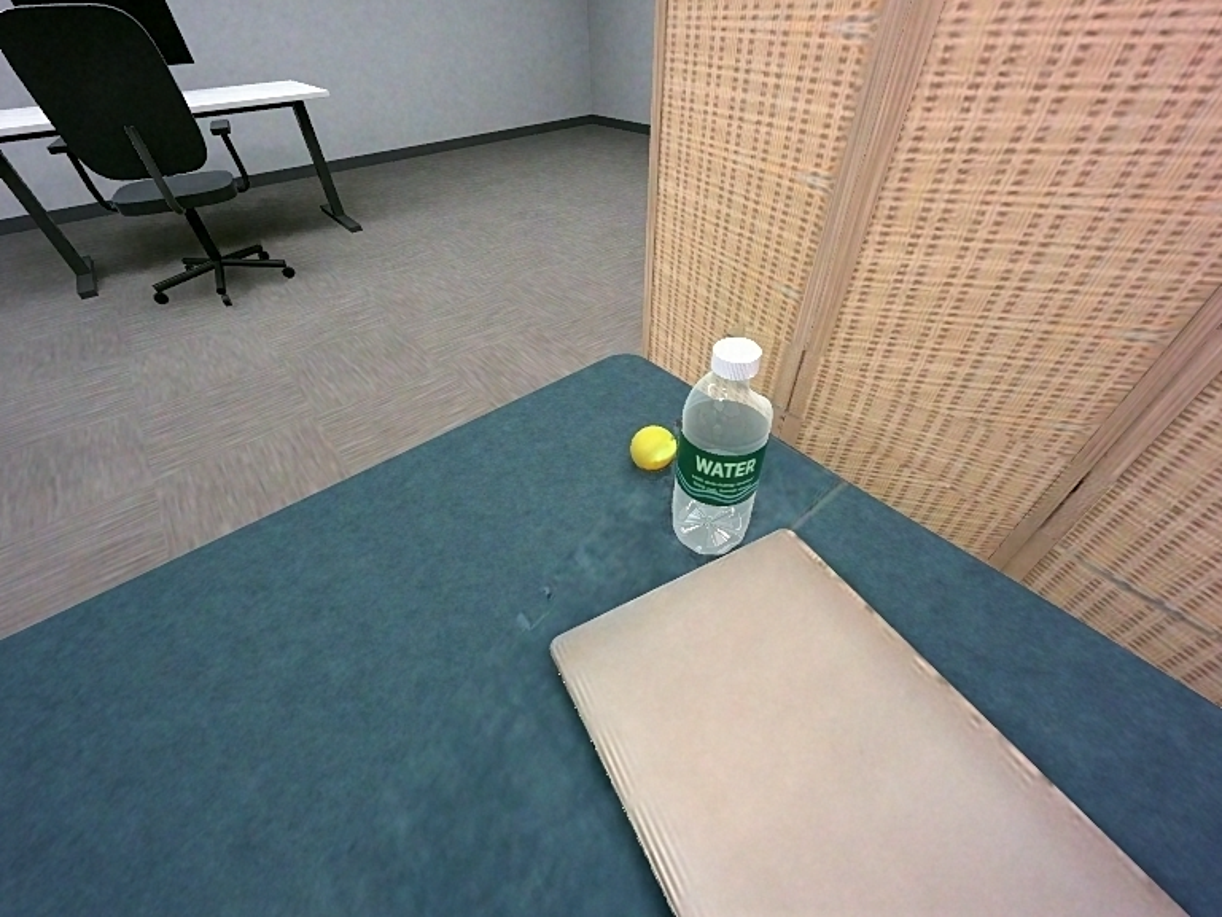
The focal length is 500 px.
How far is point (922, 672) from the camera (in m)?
0.326
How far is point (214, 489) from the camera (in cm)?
154.3
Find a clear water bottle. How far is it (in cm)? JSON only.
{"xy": [727, 479], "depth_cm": 35.5}
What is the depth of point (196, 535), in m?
1.409
